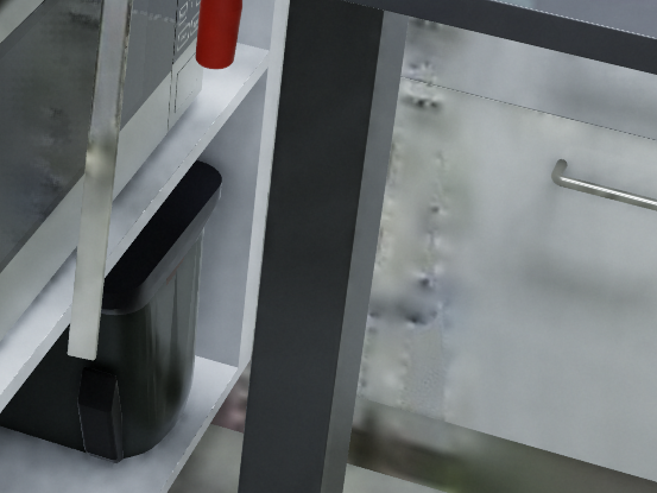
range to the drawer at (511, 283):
6.9 feet.
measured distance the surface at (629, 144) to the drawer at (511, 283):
0.7 feet.
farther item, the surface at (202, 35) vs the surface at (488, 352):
The surface at (488, 352).
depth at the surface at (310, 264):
4.7 feet.
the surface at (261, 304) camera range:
4.8 feet.
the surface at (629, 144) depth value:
6.5 feet.
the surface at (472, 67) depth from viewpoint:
6.6 feet.
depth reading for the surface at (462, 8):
3.4 feet.
